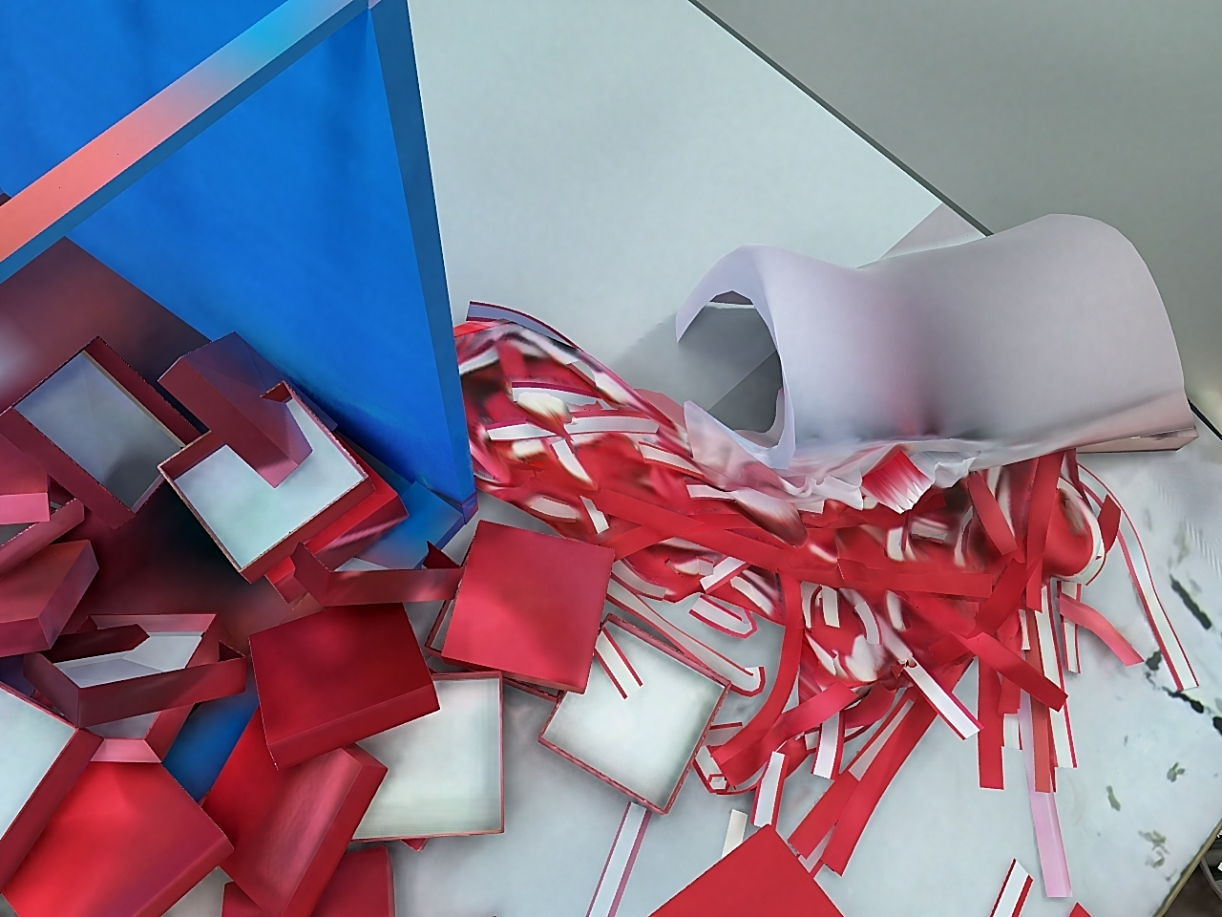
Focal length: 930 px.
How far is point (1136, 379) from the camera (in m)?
0.620
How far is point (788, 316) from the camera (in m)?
0.476
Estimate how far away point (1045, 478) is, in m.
0.645
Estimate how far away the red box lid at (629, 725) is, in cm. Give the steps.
Real span ≈ 9.3 cm
Edge pixels: (600, 778), (674, 648)
Apparent span = √((674 - 600)² + (778 - 648)²) = 150 px
Depth = focal length · real span / apparent span = 930 · 9.3 / 150 = 57.7 cm
